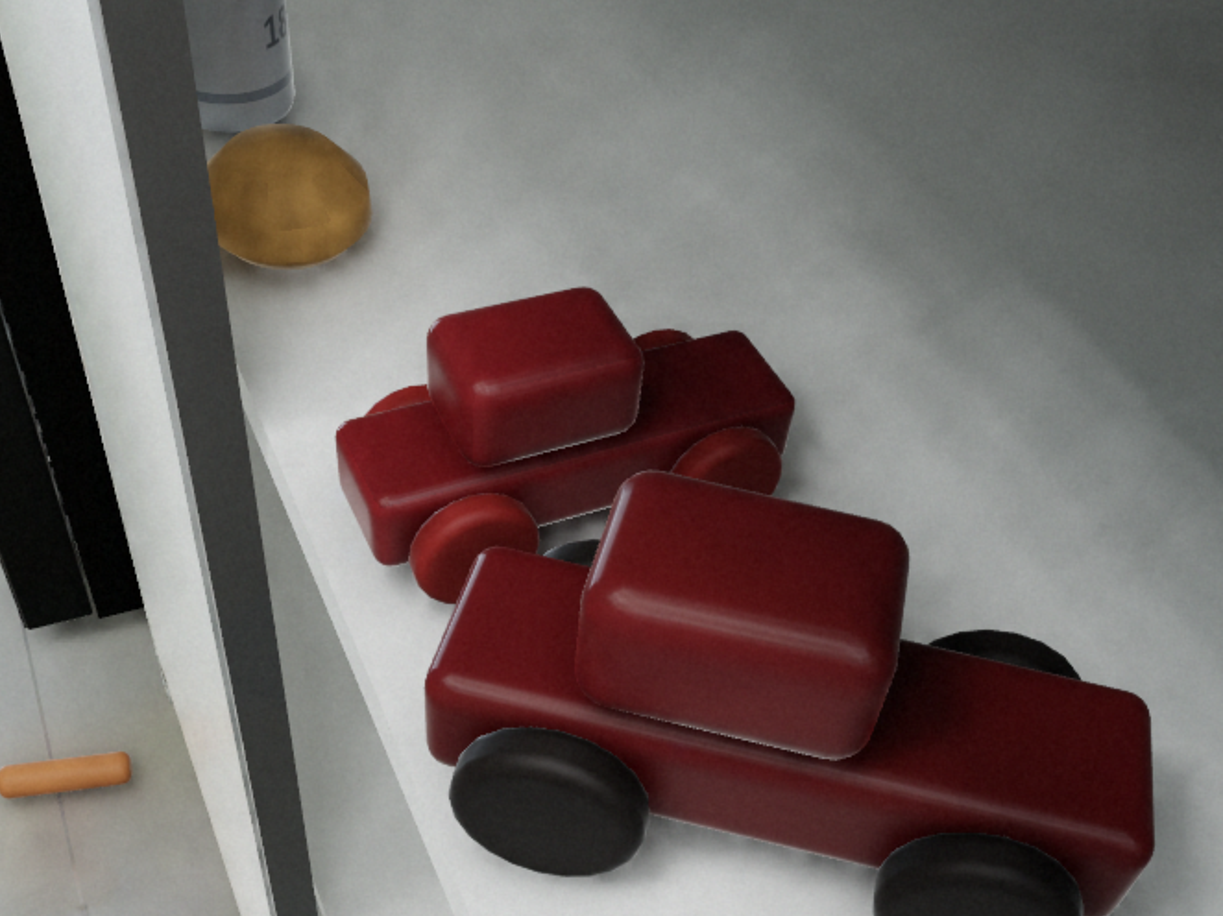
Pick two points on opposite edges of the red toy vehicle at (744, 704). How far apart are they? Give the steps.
Actual span ≈ 16.2 cm
Opposite edges: (443, 631), (1154, 804)
Span in pixels = √((1154 - 443)² + (804 - 631)²) = 732 px
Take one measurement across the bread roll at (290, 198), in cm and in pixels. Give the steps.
Actual span ≈ 5.1 cm
Opposite edges: (280, 124), (301, 269)
Span in pixels = √((301 - 280)² + (269 - 124)²) = 147 px
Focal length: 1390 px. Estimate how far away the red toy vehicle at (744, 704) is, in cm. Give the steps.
Depth = focal length × actual span / span in pixels = 1390 × 16.2 / 732 = 30.8 cm
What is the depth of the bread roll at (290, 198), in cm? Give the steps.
Depth = focal length × actual span / span in pixels = 1390 × 5.1 / 147 = 48.2 cm
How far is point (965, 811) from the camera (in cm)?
30.0
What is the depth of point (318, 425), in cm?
42.5
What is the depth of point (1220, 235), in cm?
55.1
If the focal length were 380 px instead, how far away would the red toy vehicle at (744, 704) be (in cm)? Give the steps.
Depth = focal length × actual span / span in pixels = 380 × 16.2 / 732 = 8.4 cm
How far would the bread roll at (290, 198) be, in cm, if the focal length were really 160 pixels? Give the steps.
Depth = focal length × actual span / span in pixels = 160 × 5.1 / 147 = 5.6 cm
